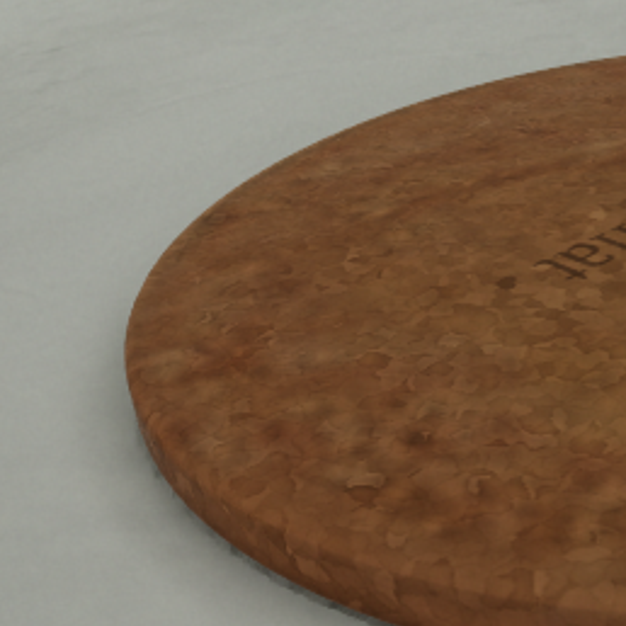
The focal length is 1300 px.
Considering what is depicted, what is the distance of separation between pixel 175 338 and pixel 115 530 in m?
0.035

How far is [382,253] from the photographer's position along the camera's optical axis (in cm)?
20.8

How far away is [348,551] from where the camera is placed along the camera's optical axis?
141mm

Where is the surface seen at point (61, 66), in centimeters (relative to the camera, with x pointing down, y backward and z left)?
(-7.6, -40.0, 7.7)

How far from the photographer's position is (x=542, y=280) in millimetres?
189

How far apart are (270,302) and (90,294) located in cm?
5.1

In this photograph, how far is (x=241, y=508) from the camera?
153 mm

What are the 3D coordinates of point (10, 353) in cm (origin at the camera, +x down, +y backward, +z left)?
(0.7, -22.2, 5.1)

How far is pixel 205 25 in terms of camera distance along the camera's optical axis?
417mm

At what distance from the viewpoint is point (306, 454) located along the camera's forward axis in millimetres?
159

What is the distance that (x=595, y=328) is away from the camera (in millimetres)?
173

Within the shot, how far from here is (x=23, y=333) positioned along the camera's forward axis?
0.228 meters

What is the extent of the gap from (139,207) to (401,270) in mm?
91

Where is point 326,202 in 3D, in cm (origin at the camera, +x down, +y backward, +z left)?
(-2.0, -23.2, -0.2)

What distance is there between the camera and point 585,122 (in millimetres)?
246
